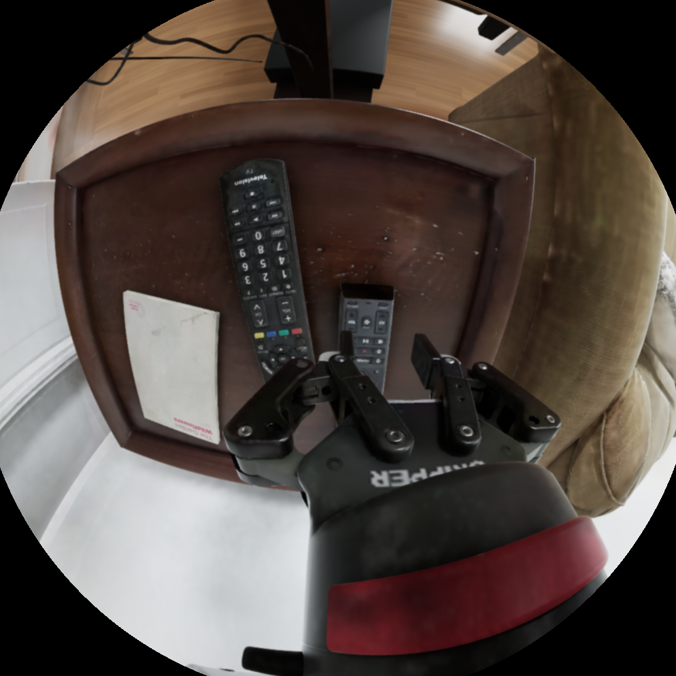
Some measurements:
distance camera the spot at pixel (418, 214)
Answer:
about 17.9 cm
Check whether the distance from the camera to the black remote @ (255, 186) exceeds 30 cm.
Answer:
no
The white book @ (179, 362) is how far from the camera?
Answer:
about 22.9 cm
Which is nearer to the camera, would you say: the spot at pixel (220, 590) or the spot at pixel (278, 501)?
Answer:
the spot at pixel (220, 590)
